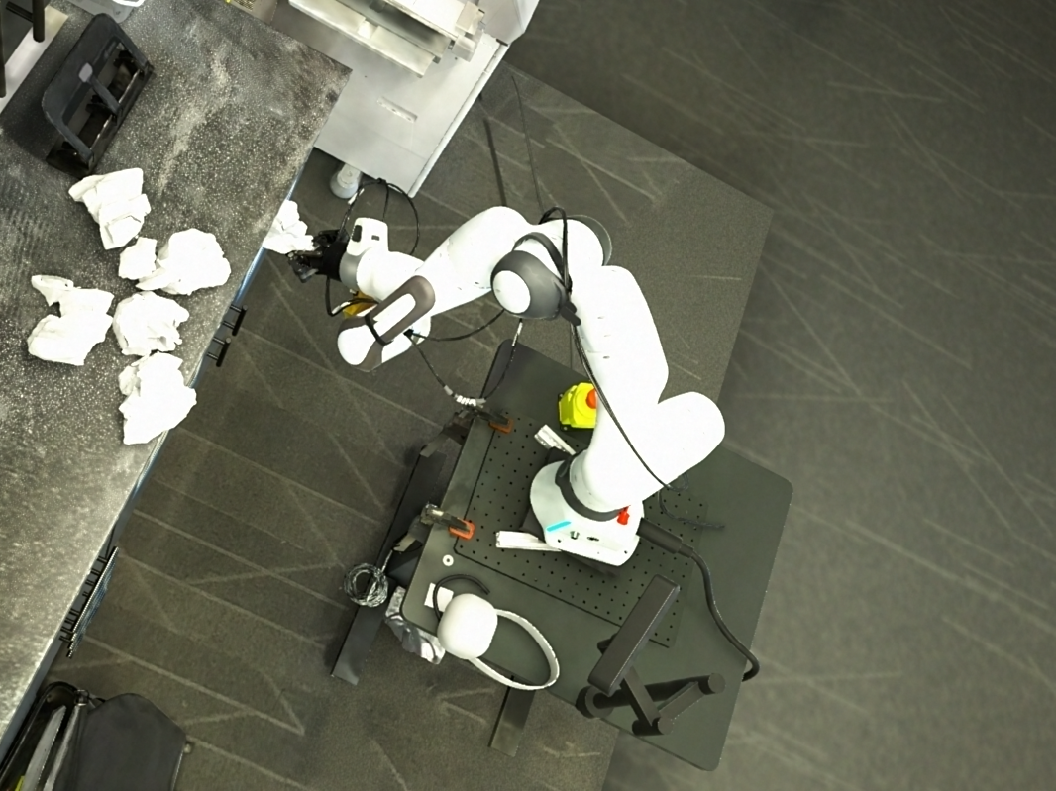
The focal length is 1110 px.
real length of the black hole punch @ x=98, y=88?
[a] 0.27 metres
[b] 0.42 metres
a
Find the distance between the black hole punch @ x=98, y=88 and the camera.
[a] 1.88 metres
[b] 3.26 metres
a
